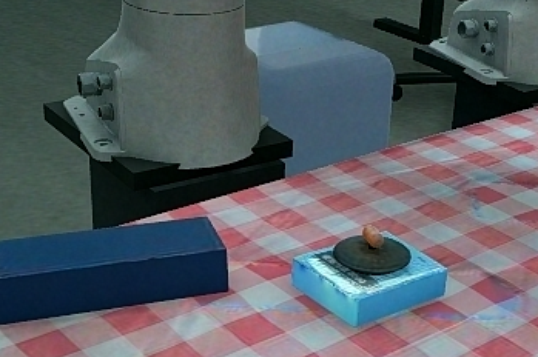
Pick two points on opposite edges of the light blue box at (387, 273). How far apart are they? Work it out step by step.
True size ≈ 10.0 cm
Opposite edges: (308, 296), (434, 260)
Size in pixels = √((434 - 308)² + (296 - 260)²) = 131 px
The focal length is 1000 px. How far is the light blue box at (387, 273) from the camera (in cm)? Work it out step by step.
Distance from the camera = focal length × true size / size in pixels = 1000 × 10.0 / 131 = 76.3 cm
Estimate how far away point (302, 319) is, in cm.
71.7
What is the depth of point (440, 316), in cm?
73.7
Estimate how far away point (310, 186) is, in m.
0.93
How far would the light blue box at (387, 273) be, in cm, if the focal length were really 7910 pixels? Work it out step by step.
Distance from the camera = focal length × true size / size in pixels = 7910 × 10.0 / 131 = 603.8 cm
